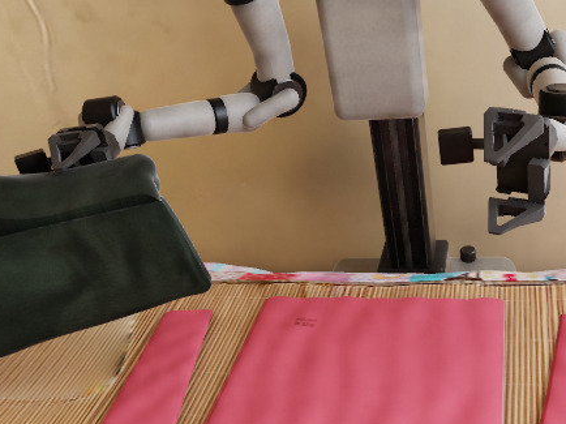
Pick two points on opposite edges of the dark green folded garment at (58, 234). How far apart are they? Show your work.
Actual size ≈ 21.5 cm
Edges: (39, 173), (88, 328)
Size in the image = sqrt((88 - 39)^2 + (328 - 173)^2) = 163 px
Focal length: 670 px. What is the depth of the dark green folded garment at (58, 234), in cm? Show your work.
Depth = focal length * actual size / size in the image = 670 * 21.5 / 163 = 88.4 cm
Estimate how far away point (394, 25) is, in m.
1.113
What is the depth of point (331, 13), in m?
1.120
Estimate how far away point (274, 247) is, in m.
1.916
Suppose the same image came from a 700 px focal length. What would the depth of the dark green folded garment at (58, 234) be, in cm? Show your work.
Depth = focal length * actual size / size in the image = 700 * 21.5 / 163 = 92.3 cm
